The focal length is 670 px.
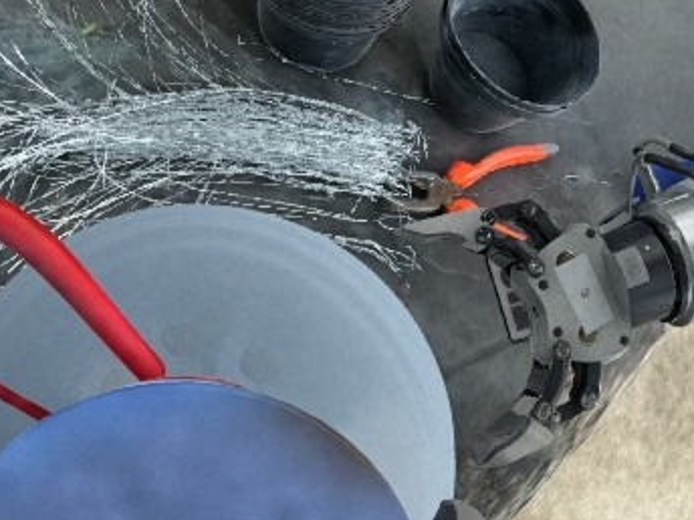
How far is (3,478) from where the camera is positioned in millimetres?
69

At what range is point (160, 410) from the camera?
0.249 feet

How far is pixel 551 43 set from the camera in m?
0.599

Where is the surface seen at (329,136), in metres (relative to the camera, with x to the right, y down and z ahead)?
(-0.013, -0.107, 0.576)

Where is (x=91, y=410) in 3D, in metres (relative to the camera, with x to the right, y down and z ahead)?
(-0.030, 0.018, 0.074)

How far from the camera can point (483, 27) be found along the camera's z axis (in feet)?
2.072

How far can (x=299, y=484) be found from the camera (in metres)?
0.079

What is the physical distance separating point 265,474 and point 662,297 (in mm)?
320

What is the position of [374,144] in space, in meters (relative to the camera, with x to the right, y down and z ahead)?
(0.025, -0.098, 0.568)

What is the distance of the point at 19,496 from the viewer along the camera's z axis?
7.0 cm

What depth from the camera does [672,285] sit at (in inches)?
13.35

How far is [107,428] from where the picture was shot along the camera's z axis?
0.074 m

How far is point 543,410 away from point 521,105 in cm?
28.1

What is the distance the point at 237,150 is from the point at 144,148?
0.082 meters

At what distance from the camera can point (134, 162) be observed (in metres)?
0.543

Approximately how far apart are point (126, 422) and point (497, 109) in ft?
1.730
